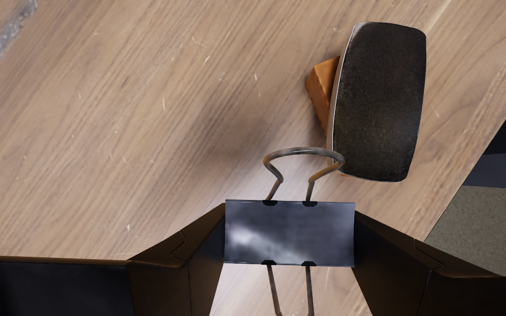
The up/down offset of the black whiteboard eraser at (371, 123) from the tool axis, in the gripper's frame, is 3.5 cm up.
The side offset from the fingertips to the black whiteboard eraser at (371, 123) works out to 6.8 cm right.
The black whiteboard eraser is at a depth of 15.8 cm.
